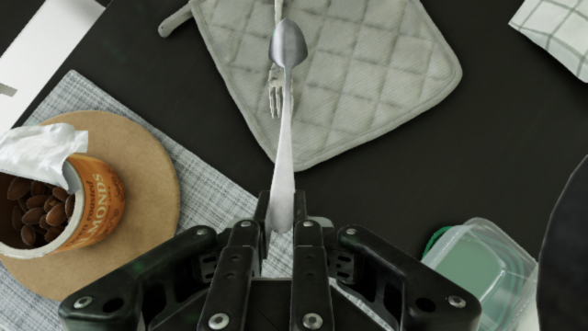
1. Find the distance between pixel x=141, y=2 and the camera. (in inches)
13.2 inches.
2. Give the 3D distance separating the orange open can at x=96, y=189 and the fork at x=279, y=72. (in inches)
7.5 inches.
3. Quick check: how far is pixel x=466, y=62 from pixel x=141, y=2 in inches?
13.5 inches.
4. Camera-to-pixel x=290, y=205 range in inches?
6.8 inches.
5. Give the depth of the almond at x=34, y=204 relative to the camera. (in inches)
10.4 inches.
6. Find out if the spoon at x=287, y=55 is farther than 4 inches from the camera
Yes.
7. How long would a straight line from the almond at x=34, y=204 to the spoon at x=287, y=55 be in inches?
9.5 inches.
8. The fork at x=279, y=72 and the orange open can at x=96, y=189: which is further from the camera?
The fork.
